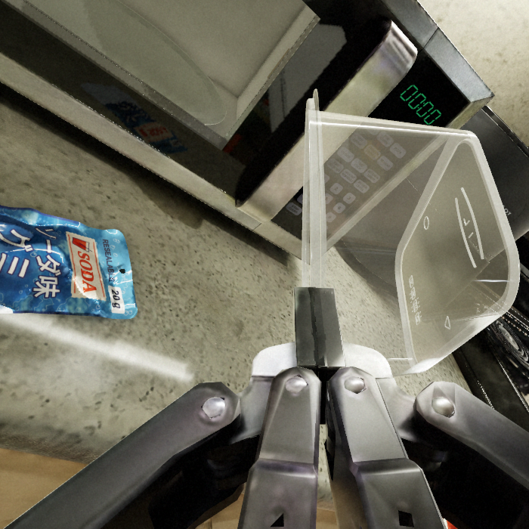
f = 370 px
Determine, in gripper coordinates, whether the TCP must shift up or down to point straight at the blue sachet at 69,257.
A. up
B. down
B.

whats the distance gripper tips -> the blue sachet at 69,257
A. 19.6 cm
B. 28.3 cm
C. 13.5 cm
A.

